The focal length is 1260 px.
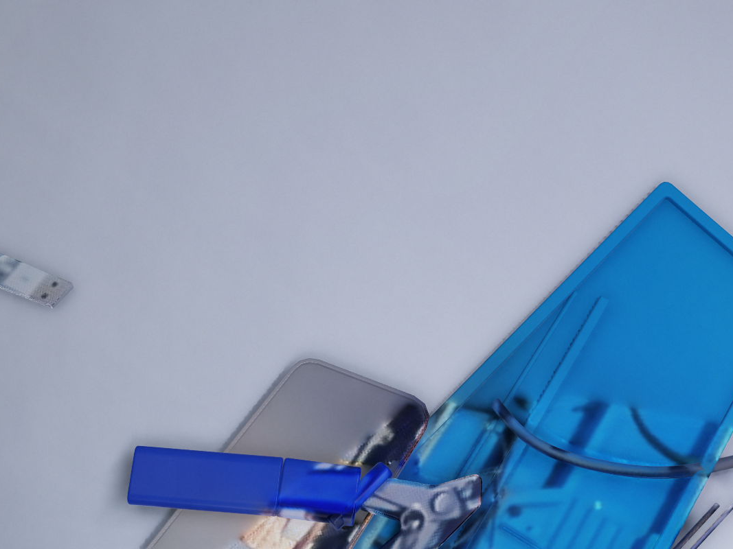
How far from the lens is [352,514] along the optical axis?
1.651ft

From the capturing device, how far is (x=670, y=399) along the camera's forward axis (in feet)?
1.784

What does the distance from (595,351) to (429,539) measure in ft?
0.372

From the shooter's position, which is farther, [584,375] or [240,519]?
[584,375]

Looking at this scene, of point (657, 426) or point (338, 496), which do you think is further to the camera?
point (657, 426)

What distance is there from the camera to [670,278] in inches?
22.19

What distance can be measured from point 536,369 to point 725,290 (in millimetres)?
95

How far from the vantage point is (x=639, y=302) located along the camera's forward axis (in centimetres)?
55.9

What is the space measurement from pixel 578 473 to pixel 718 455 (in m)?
0.060

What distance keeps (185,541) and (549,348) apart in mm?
174

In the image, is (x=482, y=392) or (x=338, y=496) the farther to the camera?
(x=482, y=392)

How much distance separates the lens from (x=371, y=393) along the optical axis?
0.534 m

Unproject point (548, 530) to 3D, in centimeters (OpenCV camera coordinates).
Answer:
(7.5, 10.6, 52.2)

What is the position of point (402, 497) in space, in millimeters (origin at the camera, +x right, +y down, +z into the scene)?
(14, 90, 509)

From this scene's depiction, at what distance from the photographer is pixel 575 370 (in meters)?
0.546

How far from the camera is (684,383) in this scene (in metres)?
0.547

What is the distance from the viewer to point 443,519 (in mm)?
508
